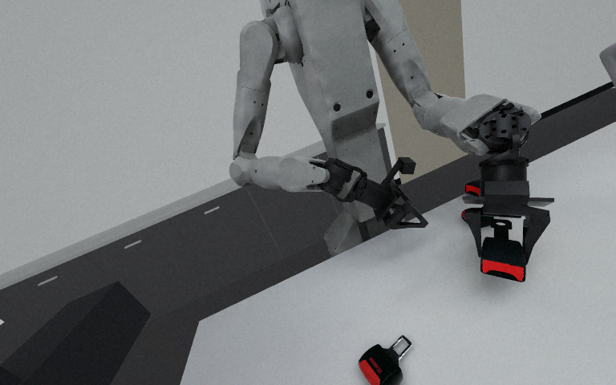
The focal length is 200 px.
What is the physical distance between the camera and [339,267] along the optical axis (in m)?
0.517

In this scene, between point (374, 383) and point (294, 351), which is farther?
point (294, 351)

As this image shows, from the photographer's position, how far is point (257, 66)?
0.640 m

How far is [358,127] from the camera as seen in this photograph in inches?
28.82

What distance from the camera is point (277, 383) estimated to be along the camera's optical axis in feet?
1.106

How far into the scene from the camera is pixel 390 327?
0.352m

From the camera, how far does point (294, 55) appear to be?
2.179 feet

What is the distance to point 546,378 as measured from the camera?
24.3 cm

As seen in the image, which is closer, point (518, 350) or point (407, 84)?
point (518, 350)

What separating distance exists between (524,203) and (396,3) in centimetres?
74.7

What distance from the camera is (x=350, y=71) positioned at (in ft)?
2.045

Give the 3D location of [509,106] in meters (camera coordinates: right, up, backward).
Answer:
(0.331, 0.142, -0.324)

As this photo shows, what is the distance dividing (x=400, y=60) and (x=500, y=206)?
1.999ft

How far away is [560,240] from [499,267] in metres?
0.217

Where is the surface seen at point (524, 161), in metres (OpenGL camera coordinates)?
(0.343, 0.049, -0.312)

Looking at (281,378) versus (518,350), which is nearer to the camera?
(518,350)

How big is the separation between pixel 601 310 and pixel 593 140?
654 millimetres
